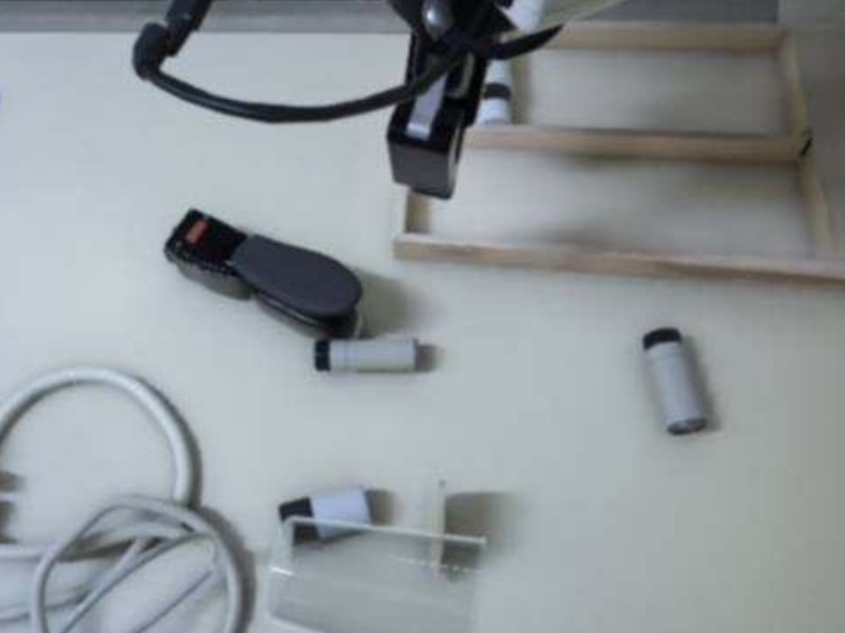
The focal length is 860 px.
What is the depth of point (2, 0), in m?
0.67
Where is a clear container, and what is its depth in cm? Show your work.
Position in the image: (422, 621)
Opposite edges: (272, 551), (481, 581)
Size in pixels = √((481 - 272)² + (581 - 551)²) = 211 px
Real size ≈ 9.8 cm
Depth = focal length × real size / size in pixels = 860 × 9.8 / 211 = 39.9 cm
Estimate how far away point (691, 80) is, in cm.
57.8
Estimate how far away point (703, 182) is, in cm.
54.2
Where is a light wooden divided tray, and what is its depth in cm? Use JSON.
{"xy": [772, 132], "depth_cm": 55.5}
